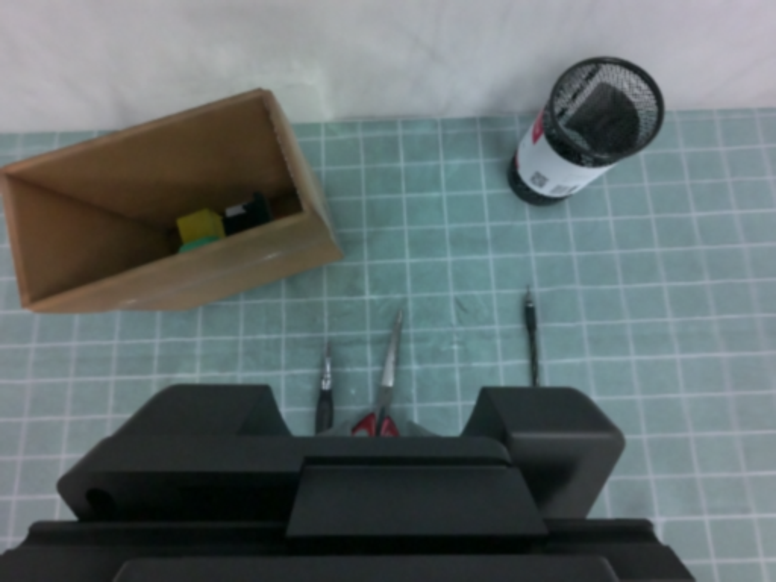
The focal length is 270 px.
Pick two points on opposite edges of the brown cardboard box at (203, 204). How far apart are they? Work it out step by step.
Real size: about 20.2 cm
Edge pixels: (13, 262), (313, 171)
Size in pixels = sqrt((313 - 13)^2 + (262 - 171)^2) = 313 px
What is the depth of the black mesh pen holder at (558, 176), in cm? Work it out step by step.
Real size: about 8.3 cm
Edge pixels: (552, 88), (606, 171)
Size in pixels = sqrt((606 - 552)^2 + (171 - 88)^2) = 99 px
Distance from the camera = focal length * real size / size in pixels = 270 * 8.3 / 99 = 22.6 cm
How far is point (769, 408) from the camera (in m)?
0.274
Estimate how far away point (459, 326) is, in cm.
29.1
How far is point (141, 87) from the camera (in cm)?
27.1
